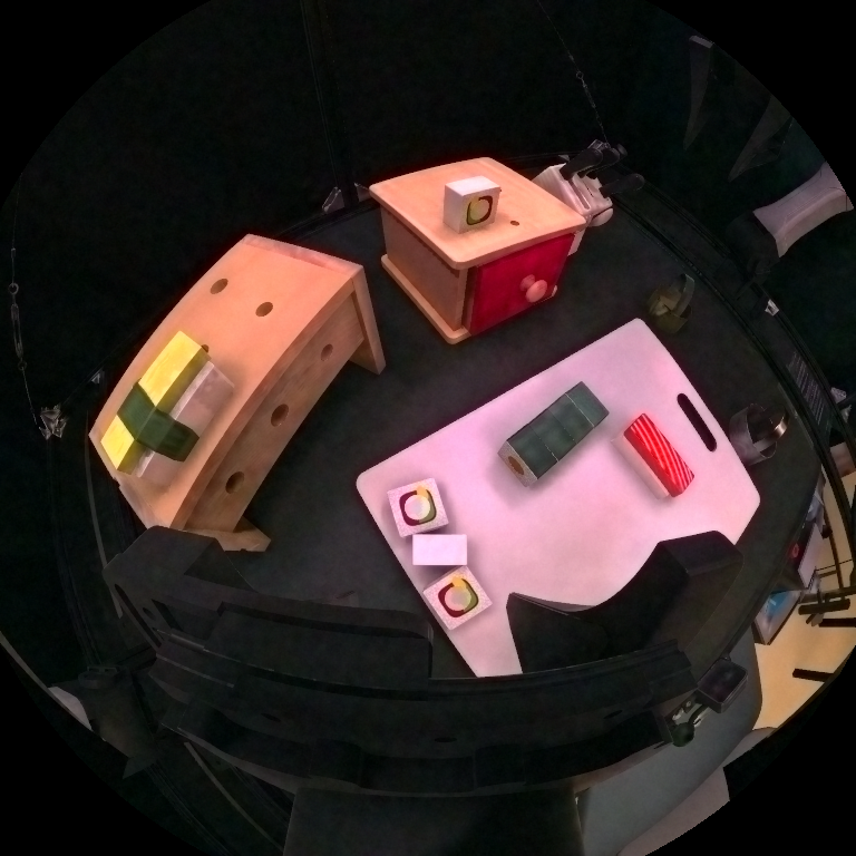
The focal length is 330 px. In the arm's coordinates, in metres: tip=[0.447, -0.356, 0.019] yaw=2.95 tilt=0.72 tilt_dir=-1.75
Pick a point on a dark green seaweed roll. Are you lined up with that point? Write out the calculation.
Dark green seaweed roll: at (589, 407)
Going straight down, the gripper lands at: (432, 581)
Offset right in the image: about 0.123 m
Offset up in the image: about 0.131 m
Image right, in the arm's axes = (cos(yaw), sin(yaw)) = (cos(2.95), sin(2.95)) = (-0.982, 0.190)
Image up, in the arm's axes = (-sin(yaw), cos(yaw)) = (-0.190, -0.982)
Move = offset right * image right + offset up * image up = 0.123 * (-0.982, 0.190) + 0.131 * (-0.190, -0.982) = (-0.146, -0.105) m
New position = tip + move = (0.447, -0.356) + (-0.146, -0.105) = (0.301, -0.461) m
Distance to move = sqrt((-0.146)^2 + (-0.105)^2) = 0.180 m
Lined up (within 0.02 m)? 0.180 >= 0.02, so no
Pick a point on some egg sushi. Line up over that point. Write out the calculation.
Egg sushi: at (183, 389)
Going straight down, the gripper lands at: (432, 581)
Offset right in the image: about -0.126 m
Offset up in the image: about 0.090 m
Image right, in the arm's axes = (cos(yaw), sin(yaw)) = (cos(2.95), sin(2.95)) = (-0.982, 0.190)
Image up, in the arm's axes = (-sin(yaw), cos(yaw)) = (-0.190, -0.982)
Move = offset right * image right + offset up * image up = -0.126 * (-0.982, 0.190) + 0.090 * (-0.190, -0.982) = (0.107, -0.112) m
New position = tip + move = (0.447, -0.356) + (0.107, -0.112) = (0.554, -0.468) m
Distance to move = sqrt(0.107^2 + (-0.112)^2) = 0.155 m
Lined up before moving (within 0.02 m)? 0.155 >= 0.02, so no
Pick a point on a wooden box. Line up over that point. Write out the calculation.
Wooden box: at (443, 269)
Going straight down, the gripper lands at: (432, 581)
Offset right in the image: about 0.006 m
Offset up in the image: about 0.239 m
Image right, in the arm's axes = (cos(yaw), sin(yaw)) = (cos(2.95), sin(2.95)) = (-0.982, 0.190)
Image up, in the arm's axes = (-sin(yaw), cos(yaw)) = (-0.190, -0.982)
Move = offset right * image right + offset up * image up = 0.006 * (-0.982, 0.190) + 0.239 * (-0.190, -0.982) = (-0.051, -0.234) m
New position = tip + move = (0.447, -0.356) + (-0.051, -0.234) = (0.396, -0.590) m
Distance to move = sqrt((-0.051)^2 + (-0.234)^2) = 0.239 m
Lined up before moving (within 0.02 m)? 0.239 >= 0.02, so no
